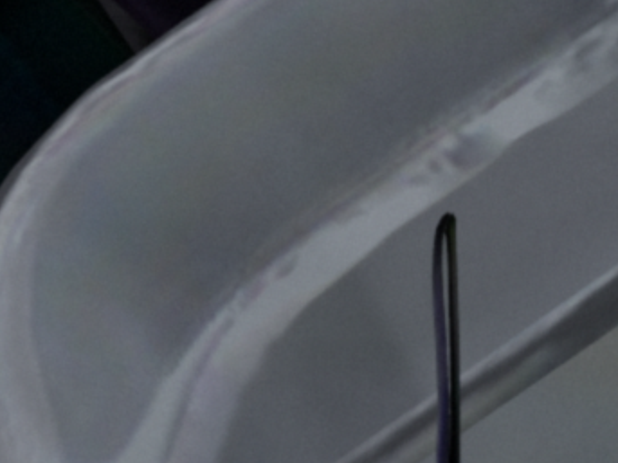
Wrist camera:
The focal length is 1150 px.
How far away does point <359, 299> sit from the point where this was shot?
It's 35.6 in away.

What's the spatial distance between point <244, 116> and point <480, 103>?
7.5 in

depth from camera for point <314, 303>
36.2 in or so.

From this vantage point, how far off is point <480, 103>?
Point <480, 103> sits about 35.4 in away.

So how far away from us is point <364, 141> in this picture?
Looks like 35.0 in.

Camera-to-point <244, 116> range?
The depth is 33.2 in.

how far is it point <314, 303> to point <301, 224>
My estimate is 2.5 in.

